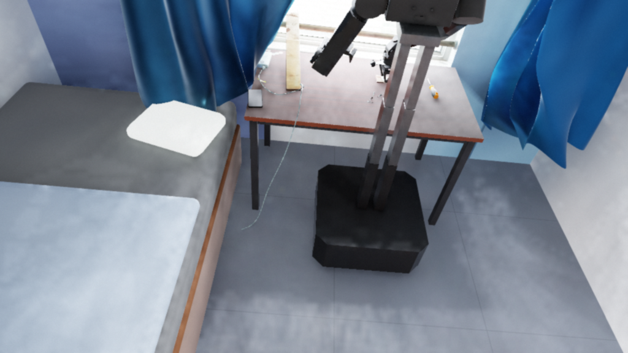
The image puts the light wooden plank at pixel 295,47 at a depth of 7.5 feet.
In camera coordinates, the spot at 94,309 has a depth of 4.4 feet.
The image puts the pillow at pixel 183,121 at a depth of 6.7 feet.
